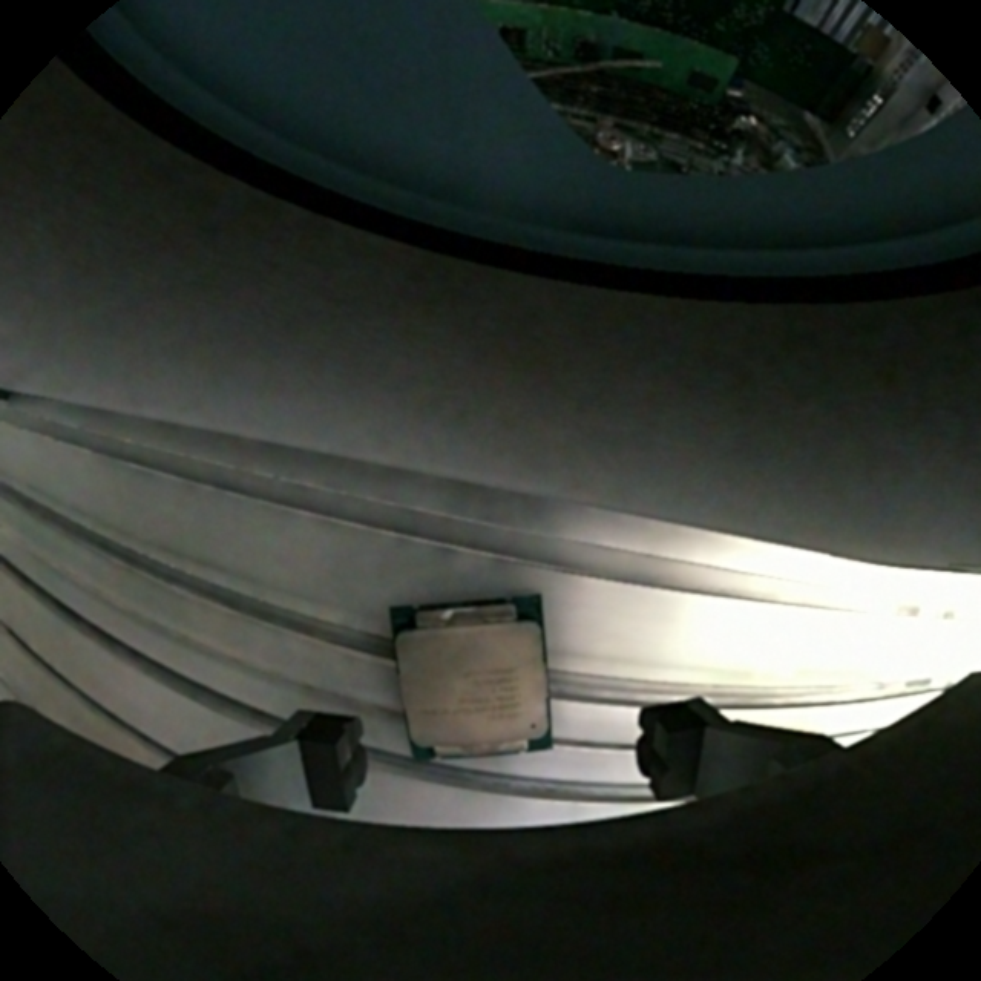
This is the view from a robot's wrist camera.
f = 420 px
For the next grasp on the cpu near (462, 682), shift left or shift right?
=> left
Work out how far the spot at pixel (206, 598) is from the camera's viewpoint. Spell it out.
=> thirteen centimetres
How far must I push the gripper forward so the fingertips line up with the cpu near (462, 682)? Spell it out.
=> three centimetres
